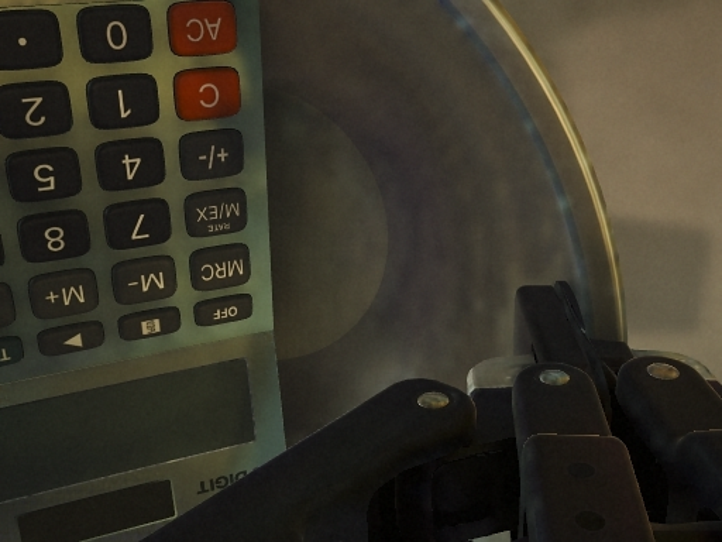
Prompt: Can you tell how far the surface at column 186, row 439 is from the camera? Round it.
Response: The camera is 0.21 m from the surface at column 186, row 439.

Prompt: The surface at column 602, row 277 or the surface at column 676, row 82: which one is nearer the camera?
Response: It looks like the surface at column 602, row 277 is nearer.

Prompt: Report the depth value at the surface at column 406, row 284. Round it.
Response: Estimated at 0.23 m.

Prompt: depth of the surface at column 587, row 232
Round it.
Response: About 0.13 m.

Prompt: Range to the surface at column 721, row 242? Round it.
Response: 0.22 m, roughly.

